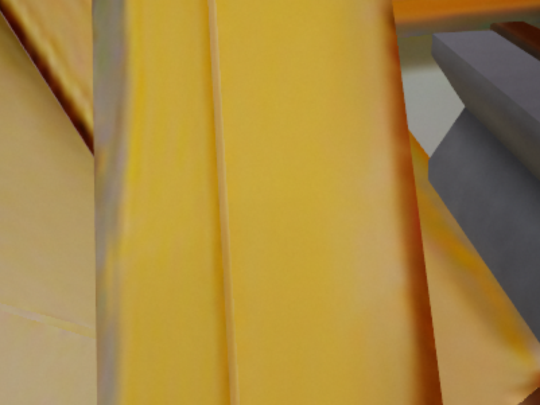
- From this vantage point, how far off is the surface at (x=318, y=363), in centimeters?
- 16.9 centimetres
- Tell which is farther away: the surface at (x=517, y=172) or the surface at (x=329, y=248).
- The surface at (x=329, y=248)
- i need the depth for the surface at (x=179, y=7)
Use centimeters.
- 20.0 centimetres
